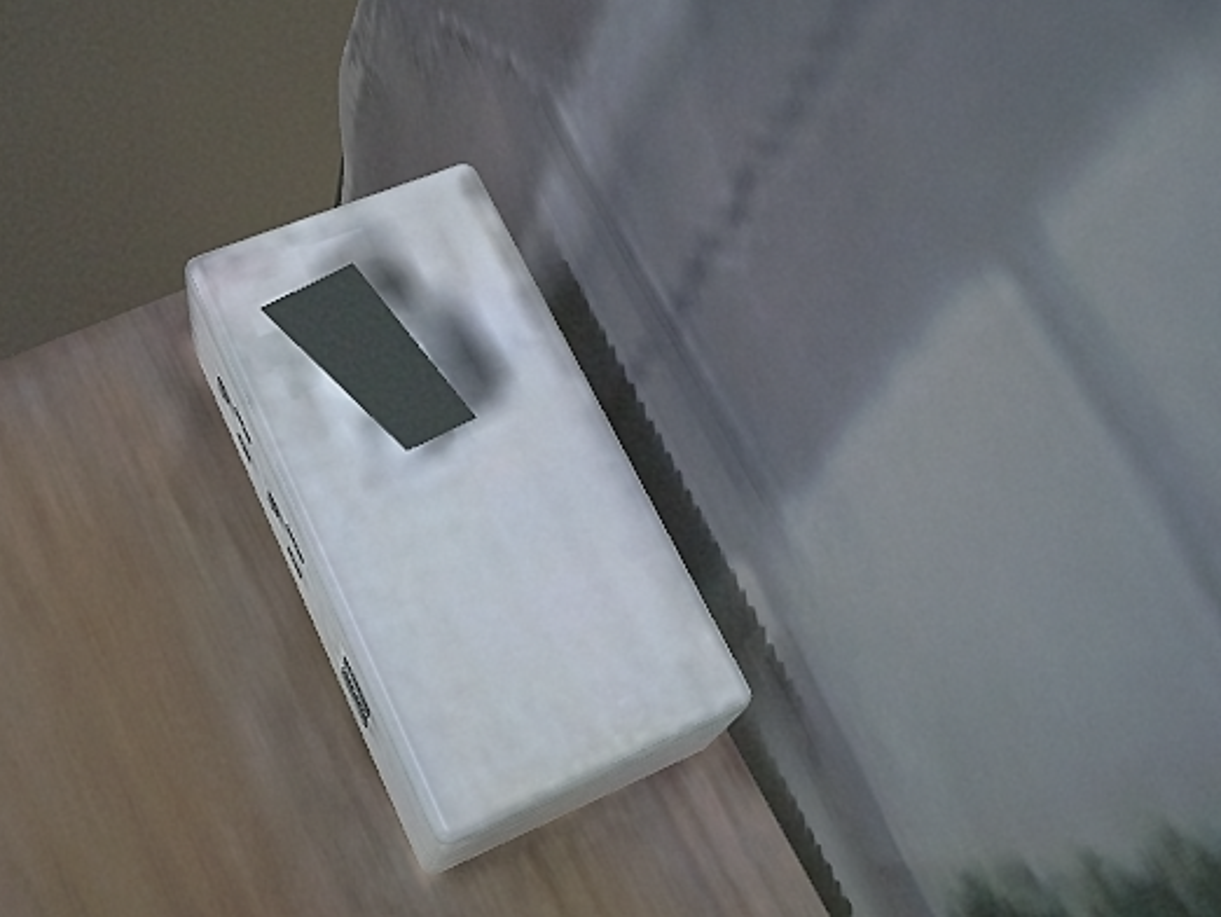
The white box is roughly 7.6 centimetres across.
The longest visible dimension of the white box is 14.0 centimetres.
